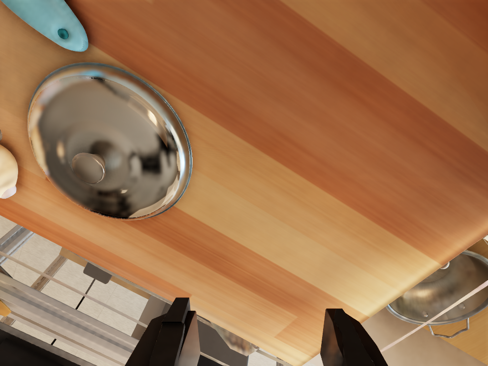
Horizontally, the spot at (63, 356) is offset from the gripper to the left.
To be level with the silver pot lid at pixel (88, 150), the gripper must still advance 7 cm.
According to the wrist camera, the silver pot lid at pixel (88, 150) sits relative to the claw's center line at 4 cm up.
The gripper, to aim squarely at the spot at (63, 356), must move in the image down.
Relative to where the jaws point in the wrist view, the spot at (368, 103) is 7 cm up.
